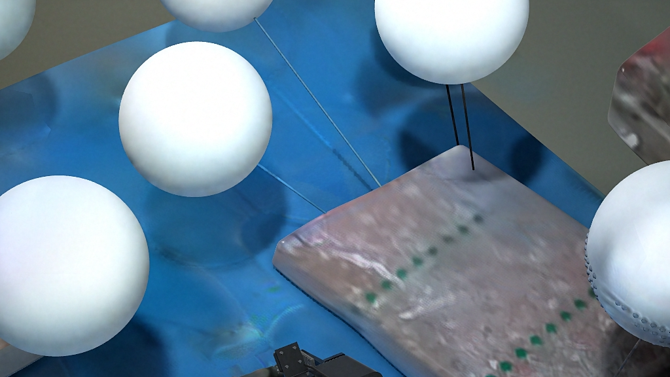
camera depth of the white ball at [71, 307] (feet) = 4.4
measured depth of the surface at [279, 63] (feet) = 6.9
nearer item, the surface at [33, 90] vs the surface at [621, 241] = surface at [621, 241]
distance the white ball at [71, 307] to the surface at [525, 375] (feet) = 2.0
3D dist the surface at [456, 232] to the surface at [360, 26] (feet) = 1.7
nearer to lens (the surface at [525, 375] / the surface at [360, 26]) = surface at [525, 375]
